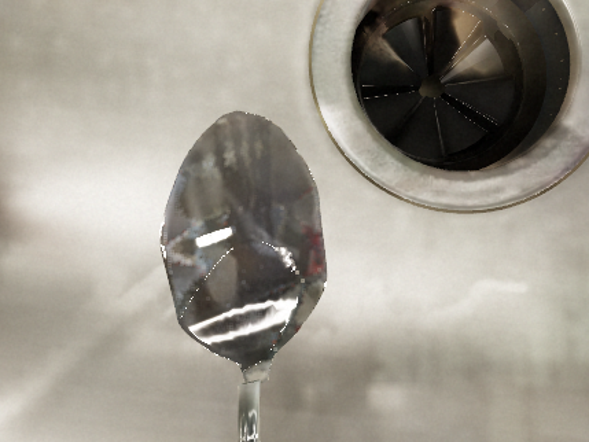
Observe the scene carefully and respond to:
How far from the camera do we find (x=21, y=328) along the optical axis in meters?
0.237

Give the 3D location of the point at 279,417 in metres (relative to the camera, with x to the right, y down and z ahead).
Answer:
(-0.007, 0.075, 0.242)

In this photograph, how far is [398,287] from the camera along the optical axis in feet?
0.806

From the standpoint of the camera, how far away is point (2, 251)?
0.776ft

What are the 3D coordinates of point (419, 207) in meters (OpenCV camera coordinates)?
(0.047, -0.005, 0.247)

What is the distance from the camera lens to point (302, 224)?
7.53 inches

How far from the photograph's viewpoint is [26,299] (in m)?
0.237

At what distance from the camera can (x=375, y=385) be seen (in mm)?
244

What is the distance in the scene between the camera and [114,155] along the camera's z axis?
0.240 meters

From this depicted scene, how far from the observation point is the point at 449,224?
0.248 meters

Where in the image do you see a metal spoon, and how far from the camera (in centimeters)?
[267,227], 19.7 centimeters
